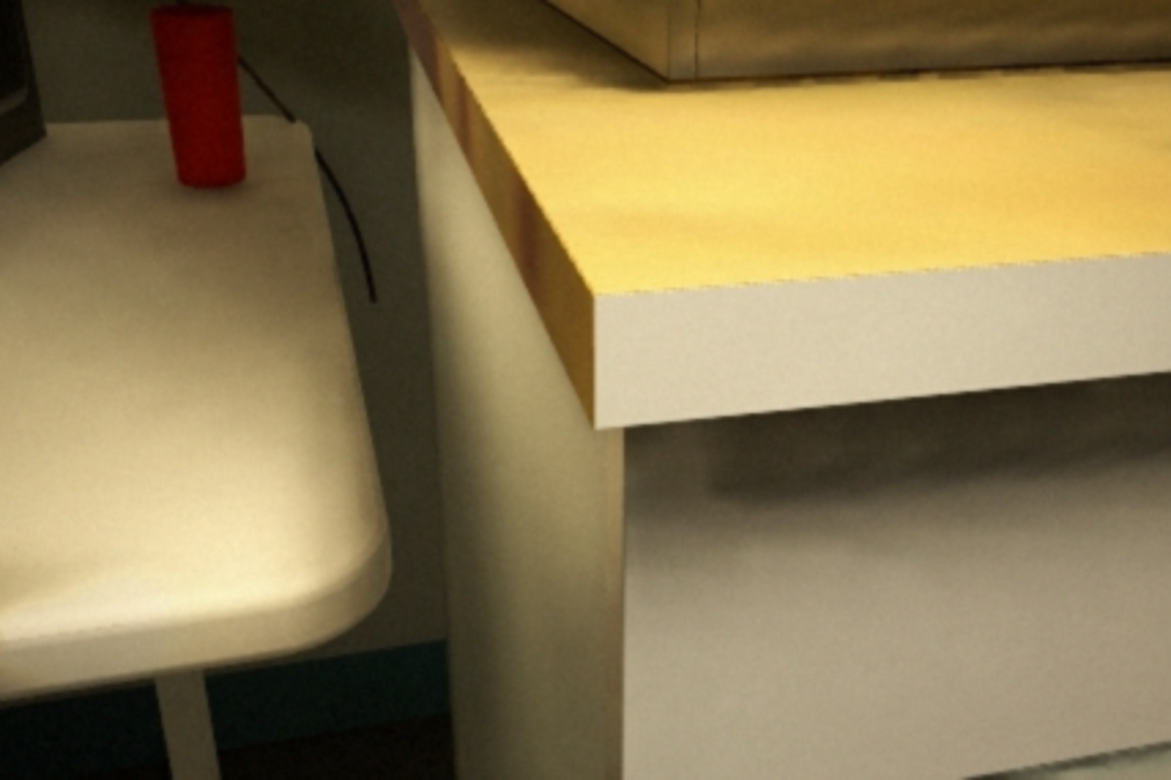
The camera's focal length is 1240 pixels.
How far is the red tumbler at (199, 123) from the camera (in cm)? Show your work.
Real span ≈ 13.1 cm
Opposite edges: (190, 6), (204, 188)
Span in pixels = √((204 - 190)² + (188 - 6)²) = 183 px
Depth = focal length · real span / span in pixels = 1240 · 13.1 / 183 = 88.8 cm
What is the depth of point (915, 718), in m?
0.320
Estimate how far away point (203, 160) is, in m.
0.889
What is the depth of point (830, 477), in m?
0.281
